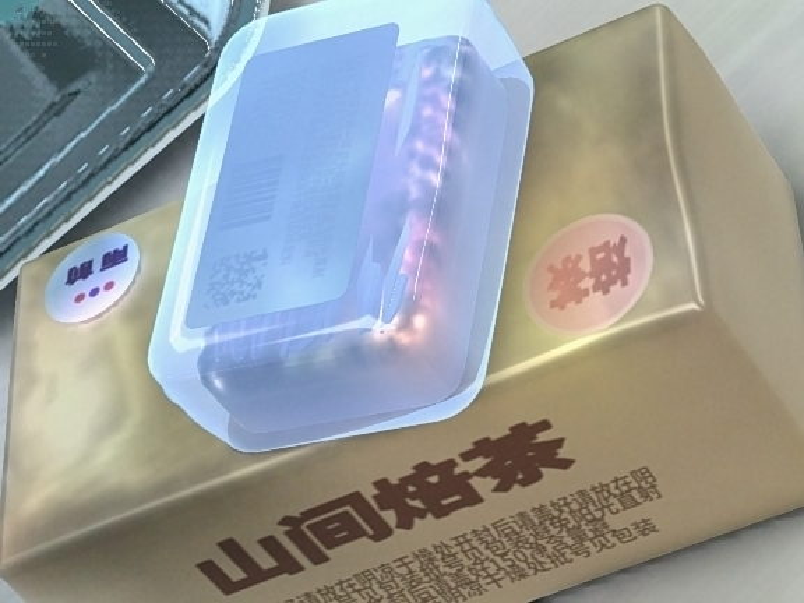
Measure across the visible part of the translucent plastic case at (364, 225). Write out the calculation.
True size: about 6.5 cm
Endpoints: (185, 193), (507, 251)
Size in pixels = sqrt((507 - 185)^2 + (251 - 193)^2) = 327 px
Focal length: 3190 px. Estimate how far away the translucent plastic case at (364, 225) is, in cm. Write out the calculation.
Distance from the camera = focal length * true size / size in pixels = 3190 * 6.5 / 327 = 63.4 cm
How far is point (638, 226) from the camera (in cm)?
60.7
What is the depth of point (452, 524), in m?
0.63
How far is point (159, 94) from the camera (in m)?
0.80
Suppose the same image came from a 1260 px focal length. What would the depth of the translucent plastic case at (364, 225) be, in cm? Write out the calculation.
Distance from the camera = focal length * true size / size in pixels = 1260 * 6.5 / 327 = 25.0 cm
